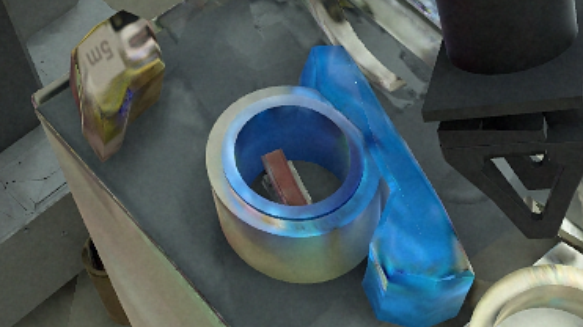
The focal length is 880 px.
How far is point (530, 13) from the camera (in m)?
0.359
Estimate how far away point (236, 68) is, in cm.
61.4
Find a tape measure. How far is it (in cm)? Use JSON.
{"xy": [117, 65], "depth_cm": 57.0}
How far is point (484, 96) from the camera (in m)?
0.368
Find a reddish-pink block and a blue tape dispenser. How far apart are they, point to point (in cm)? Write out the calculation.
Reddish-pink block: at (272, 169), depth ≈ 53.6 cm
Blue tape dispenser: at (379, 194), depth ≈ 51.0 cm
Offset in the image plane ≈ 6.3 cm
Depth offset = 53.6 - 51.0 = 2.6 cm
Total distance = √(offset in the image plane² + depth offset²) = √(6.3² + 2.6²) = 6.8 cm
